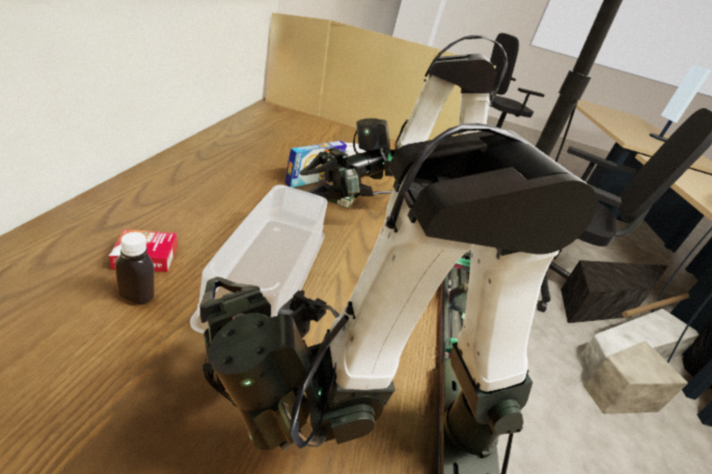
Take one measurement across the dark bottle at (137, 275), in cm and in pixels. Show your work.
Real span: about 5.4 cm
Opposite edges: (116, 278), (154, 274)
Apparent span = sqrt((154 - 116)^2 + (278 - 274)^2) = 38 px
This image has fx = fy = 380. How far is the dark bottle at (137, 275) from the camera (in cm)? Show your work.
Distance = focal length * real span / apparent span = 380 * 5.4 / 38 = 54.0 cm
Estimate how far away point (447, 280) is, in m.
0.770
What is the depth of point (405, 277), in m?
0.289
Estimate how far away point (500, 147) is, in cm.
29.6
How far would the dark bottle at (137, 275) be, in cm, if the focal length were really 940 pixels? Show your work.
Distance = focal length * real span / apparent span = 940 * 5.4 / 38 = 133.6 cm
